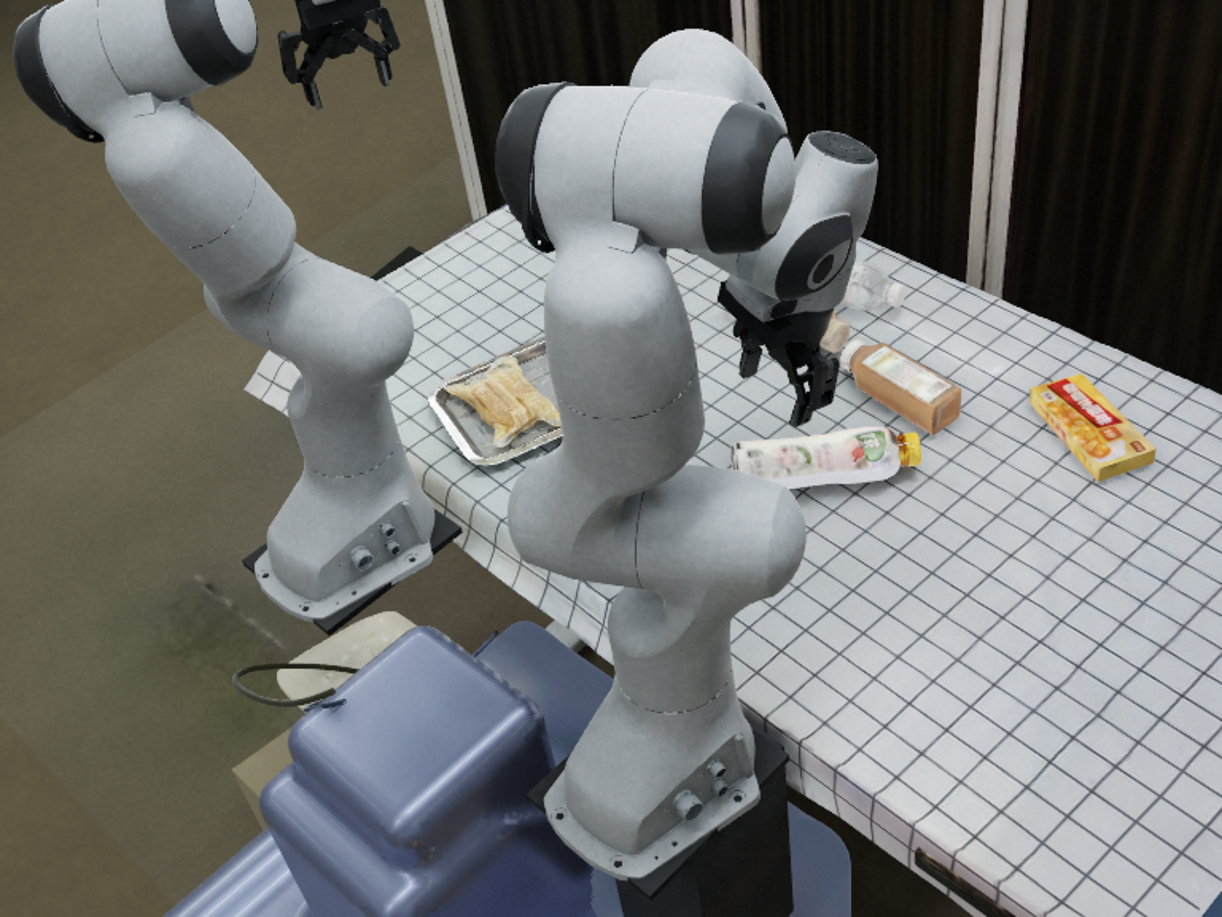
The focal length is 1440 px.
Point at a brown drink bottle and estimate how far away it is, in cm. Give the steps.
Location: (923, 403)
Edge pixels: (853, 355), (957, 418)
Size in the image = sqrt((957 - 853)**2 + (418 - 355)**2) = 122 px
Actual size ~ 15.0 cm
Depth = focal length * actual size / size in the image = 1440 * 15.0 / 122 = 177.0 cm
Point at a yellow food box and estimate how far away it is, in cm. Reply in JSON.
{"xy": [1108, 430], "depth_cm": 167.6}
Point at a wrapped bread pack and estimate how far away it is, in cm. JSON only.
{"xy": [519, 405], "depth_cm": 181.2}
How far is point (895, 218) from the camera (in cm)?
249.2
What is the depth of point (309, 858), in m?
1.49
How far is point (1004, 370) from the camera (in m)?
1.81
